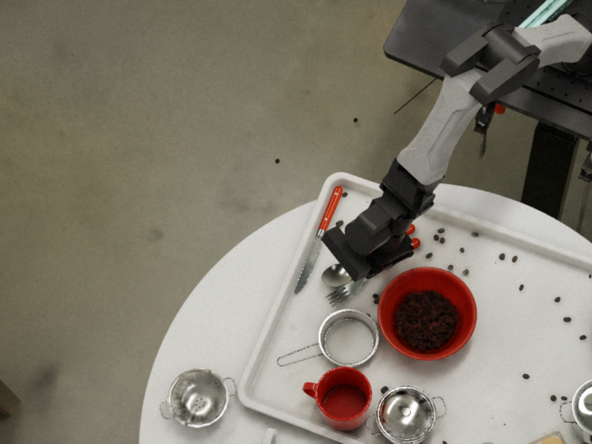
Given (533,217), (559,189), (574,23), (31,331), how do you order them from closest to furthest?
(574,23), (533,217), (559,189), (31,331)

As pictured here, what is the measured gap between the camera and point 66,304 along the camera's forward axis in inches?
134.76

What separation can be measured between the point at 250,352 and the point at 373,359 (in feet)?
0.684

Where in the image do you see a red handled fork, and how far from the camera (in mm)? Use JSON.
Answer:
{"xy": [350, 287], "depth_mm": 2622}

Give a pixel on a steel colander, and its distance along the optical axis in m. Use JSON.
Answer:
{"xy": [194, 415], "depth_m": 2.551}

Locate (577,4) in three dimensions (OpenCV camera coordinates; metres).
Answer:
(0.484, -0.374, 2.645)

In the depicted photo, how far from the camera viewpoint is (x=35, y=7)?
3.719 metres

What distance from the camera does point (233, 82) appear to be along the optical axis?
3608 millimetres

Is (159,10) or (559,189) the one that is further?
(159,10)

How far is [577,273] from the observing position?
261.1cm

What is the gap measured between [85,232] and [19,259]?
159mm

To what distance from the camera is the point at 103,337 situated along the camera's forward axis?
338.9 centimetres

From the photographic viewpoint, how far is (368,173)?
11.475 ft

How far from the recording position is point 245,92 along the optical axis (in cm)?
359.6

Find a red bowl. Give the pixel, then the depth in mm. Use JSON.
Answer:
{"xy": [388, 307], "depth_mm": 2575}

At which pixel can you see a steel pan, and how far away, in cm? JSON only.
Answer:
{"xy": [338, 344], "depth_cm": 258.5}

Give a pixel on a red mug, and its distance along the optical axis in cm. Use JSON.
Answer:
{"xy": [353, 390], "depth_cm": 255.3}

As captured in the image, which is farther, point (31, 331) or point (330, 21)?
point (330, 21)

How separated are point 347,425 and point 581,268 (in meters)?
0.485

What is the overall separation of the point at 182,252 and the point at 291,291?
86.7 centimetres

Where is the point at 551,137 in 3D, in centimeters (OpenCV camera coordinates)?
(46.6, -15.4, 281.2)

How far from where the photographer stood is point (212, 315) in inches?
103.42
